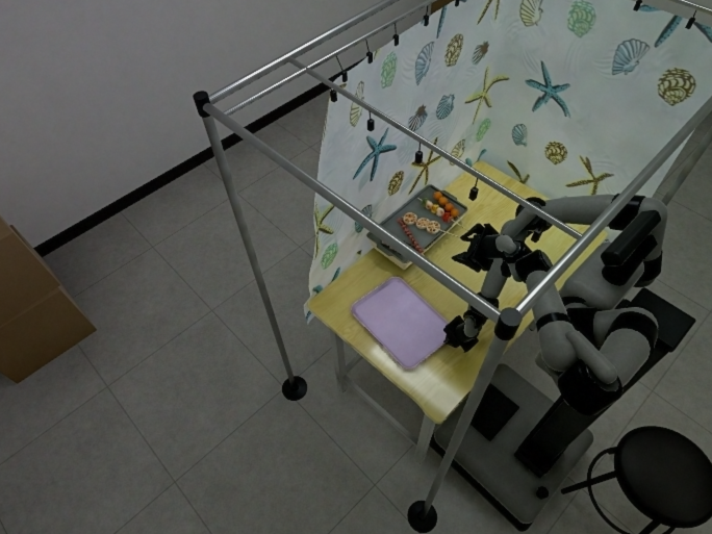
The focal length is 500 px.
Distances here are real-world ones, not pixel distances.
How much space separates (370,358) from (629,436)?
0.95m

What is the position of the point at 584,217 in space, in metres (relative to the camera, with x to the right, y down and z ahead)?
(0.562, -0.123, 1.230)

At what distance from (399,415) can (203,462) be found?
879mm

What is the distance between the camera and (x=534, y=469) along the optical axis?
6.158ft

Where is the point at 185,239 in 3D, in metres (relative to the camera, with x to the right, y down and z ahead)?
(-0.987, -0.157, 2.897)

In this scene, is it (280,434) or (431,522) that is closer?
(431,522)

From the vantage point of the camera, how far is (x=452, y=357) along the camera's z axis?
160.9 centimetres

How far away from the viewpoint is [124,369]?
2.42m

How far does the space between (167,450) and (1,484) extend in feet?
2.29

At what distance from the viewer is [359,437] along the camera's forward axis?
219.8cm

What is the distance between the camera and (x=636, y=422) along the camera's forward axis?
2.21m

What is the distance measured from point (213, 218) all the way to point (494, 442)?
2.00 m

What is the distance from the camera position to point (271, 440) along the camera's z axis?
2.20 m

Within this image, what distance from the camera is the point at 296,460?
2147 millimetres

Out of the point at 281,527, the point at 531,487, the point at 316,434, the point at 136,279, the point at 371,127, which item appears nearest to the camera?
the point at 371,127

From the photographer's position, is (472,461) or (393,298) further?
(472,461)

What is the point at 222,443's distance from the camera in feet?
7.21
